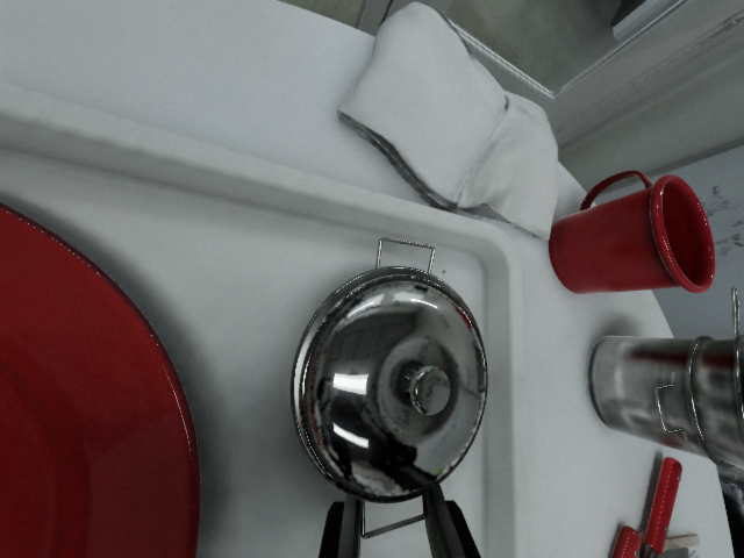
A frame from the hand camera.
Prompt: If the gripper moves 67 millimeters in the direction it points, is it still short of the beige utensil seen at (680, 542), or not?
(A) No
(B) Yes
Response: (B)

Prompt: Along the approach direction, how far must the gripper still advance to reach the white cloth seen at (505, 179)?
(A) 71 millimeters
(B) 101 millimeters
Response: (A)

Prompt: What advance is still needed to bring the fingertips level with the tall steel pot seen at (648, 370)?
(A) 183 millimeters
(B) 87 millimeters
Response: (B)

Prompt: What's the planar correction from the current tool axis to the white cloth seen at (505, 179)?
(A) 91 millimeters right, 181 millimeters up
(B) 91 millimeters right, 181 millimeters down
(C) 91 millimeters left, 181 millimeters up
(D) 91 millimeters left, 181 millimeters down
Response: (A)

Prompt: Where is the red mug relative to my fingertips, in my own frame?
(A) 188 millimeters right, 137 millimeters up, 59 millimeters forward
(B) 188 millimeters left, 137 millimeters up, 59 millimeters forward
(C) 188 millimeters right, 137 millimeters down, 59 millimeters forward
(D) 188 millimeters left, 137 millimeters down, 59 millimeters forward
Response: (A)

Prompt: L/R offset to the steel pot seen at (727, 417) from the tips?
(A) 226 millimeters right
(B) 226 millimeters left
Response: (A)

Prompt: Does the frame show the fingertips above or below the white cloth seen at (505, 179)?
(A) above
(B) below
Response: (B)

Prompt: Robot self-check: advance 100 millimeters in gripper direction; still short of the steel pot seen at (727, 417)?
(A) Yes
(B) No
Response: (B)

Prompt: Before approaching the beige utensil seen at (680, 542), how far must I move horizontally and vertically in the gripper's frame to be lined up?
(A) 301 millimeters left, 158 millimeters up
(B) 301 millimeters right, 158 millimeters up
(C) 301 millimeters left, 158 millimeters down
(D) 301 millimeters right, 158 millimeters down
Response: (D)

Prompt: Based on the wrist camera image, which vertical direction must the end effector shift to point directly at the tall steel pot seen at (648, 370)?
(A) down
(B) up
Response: (B)

